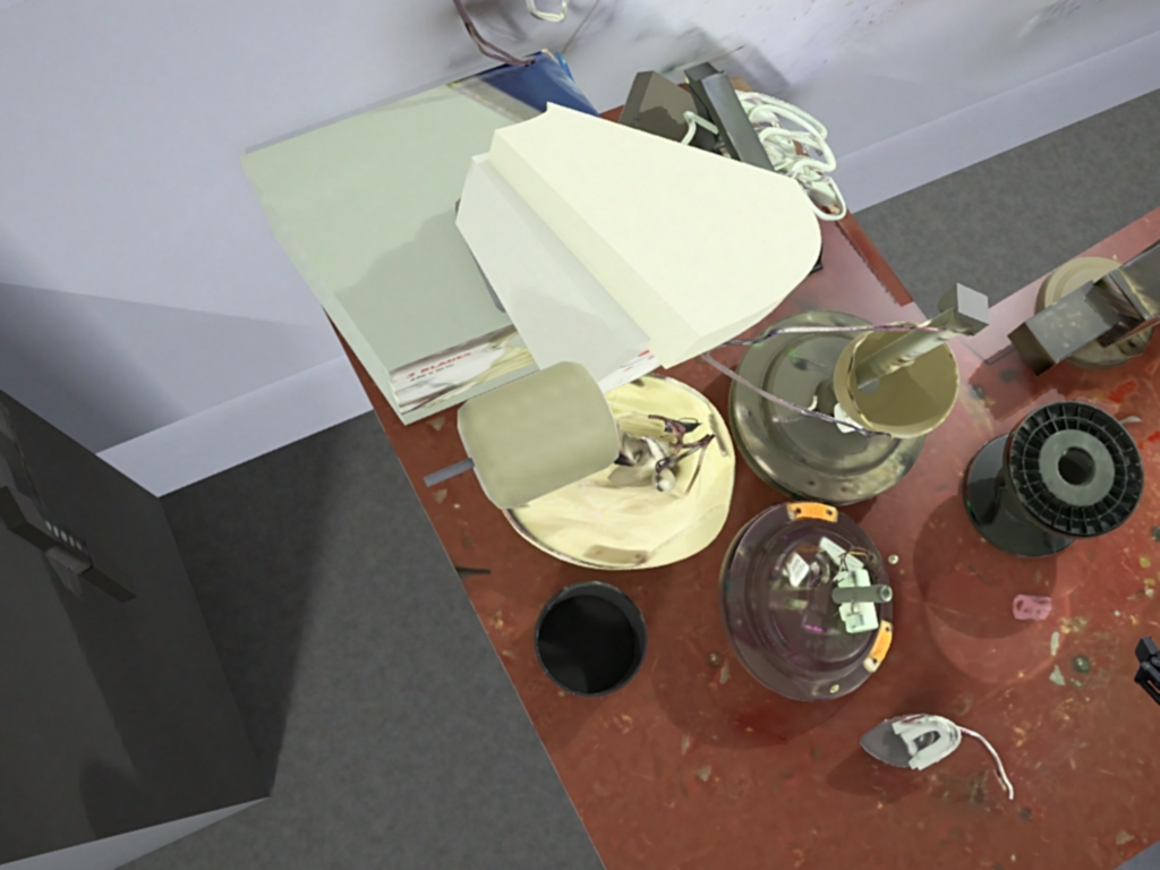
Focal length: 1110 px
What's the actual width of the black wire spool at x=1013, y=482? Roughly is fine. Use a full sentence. Side to side, the width of the black wire spool at x=1013, y=482 is about 0.18 metres.
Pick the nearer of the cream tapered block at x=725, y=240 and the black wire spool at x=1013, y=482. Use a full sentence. Of the two, the cream tapered block at x=725, y=240 and the black wire spool at x=1013, y=482, the one nearest the camera is the cream tapered block.
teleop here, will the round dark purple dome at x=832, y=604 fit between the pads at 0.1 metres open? No
